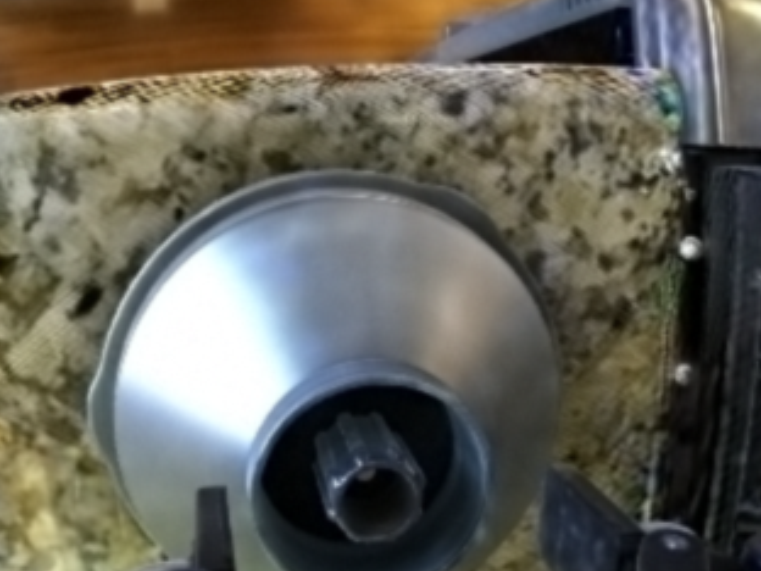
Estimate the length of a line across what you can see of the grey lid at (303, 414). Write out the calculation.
Actual size ≈ 12.7 cm
Edge pixels: (138, 524), (526, 266)
Apparent size = √((526 - 138)² + (524 - 266)²) = 466 px
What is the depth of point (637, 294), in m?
0.251
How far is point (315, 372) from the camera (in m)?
0.174
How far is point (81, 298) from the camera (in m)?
0.241
